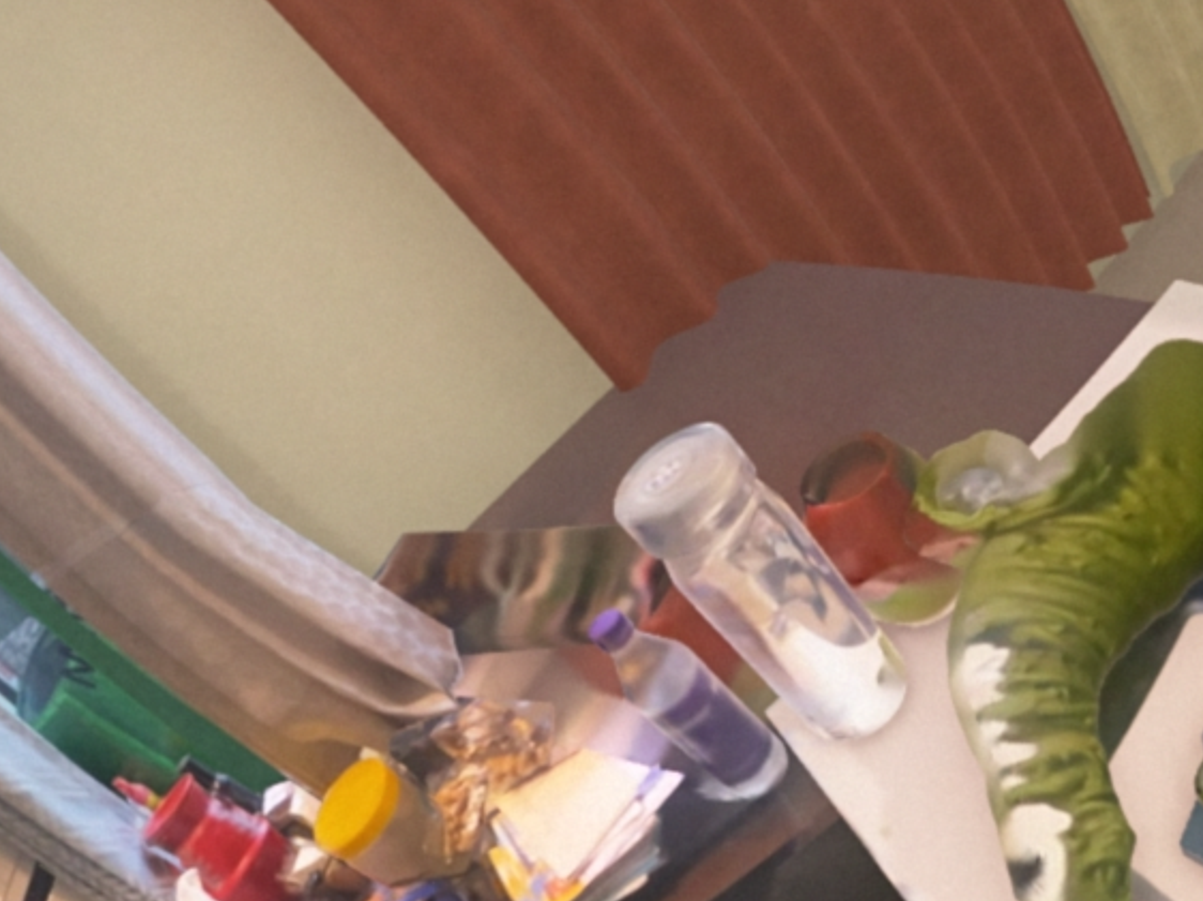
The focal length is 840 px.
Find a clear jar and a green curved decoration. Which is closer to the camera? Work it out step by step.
Clear jar: pixel (765, 615), depth ≈ 50.0 cm
Green curved decoration: pixel (1161, 484), depth ≈ 40.9 cm
Compare the depths: 40.9 < 50.0
Closer to the camera: green curved decoration
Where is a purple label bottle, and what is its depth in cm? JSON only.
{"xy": [694, 711], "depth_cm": 57.7}
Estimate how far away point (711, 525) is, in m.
0.465
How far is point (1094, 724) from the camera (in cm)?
41.1
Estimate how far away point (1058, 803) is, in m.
0.371
